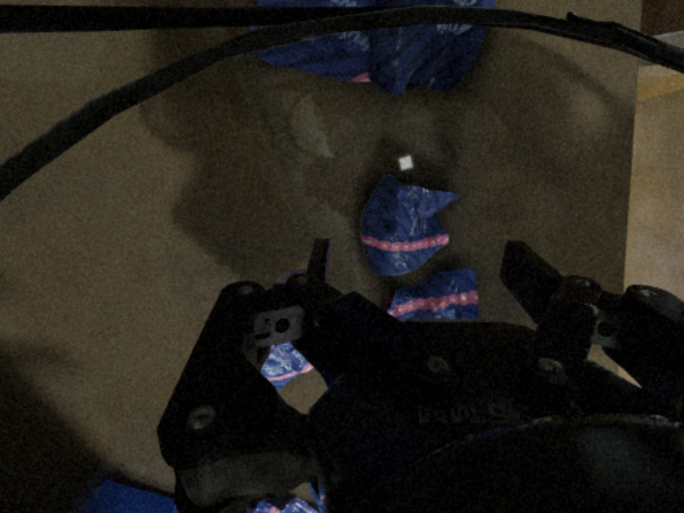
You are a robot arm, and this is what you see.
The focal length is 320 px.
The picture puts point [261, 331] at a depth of 4 inches.
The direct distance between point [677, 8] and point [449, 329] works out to 55 inches.
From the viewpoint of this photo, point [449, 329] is 4 inches away.
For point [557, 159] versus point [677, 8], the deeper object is point [677, 8].
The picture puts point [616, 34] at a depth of 3 inches.
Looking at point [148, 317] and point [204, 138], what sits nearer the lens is point [204, 138].
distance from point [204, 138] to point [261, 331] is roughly 5 inches
